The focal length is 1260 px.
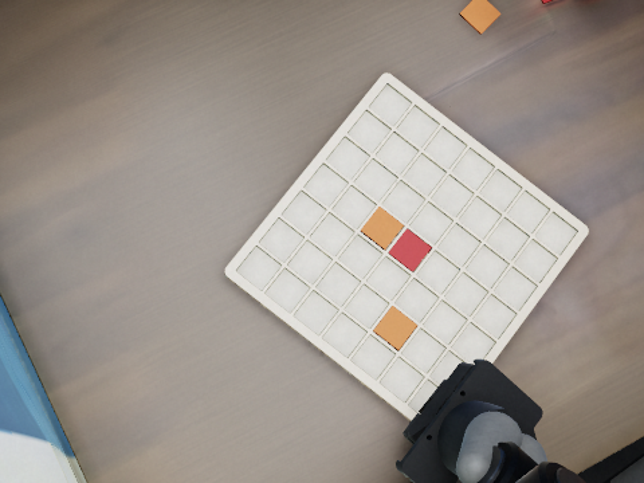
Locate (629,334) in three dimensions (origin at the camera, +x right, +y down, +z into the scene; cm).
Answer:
(25.5, 7.7, 104.2)

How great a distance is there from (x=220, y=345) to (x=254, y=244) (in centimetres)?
8.5

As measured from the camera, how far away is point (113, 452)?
38.71 inches

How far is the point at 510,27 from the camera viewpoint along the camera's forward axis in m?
1.08

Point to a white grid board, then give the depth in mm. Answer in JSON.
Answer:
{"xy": [383, 149], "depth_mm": 1044}

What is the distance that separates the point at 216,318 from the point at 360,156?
179 mm

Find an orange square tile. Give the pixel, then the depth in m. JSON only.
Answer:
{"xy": [399, 324], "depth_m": 1.016}

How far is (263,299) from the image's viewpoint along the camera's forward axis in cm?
100.9

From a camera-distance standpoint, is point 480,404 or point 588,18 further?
point 588,18

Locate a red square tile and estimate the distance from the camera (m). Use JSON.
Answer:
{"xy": [411, 246], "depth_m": 1.028}

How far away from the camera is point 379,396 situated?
100.8 cm

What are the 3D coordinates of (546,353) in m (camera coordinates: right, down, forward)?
(0.185, 0.092, 1.032)

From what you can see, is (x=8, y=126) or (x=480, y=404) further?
(x=8, y=126)

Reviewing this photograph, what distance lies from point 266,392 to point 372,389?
0.09 metres

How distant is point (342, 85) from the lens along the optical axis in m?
1.05

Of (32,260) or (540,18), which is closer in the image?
(32,260)

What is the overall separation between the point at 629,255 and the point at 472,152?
0.16 m

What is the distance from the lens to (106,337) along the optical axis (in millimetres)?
998

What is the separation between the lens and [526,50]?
3.535 ft

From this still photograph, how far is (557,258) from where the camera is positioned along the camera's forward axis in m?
1.04
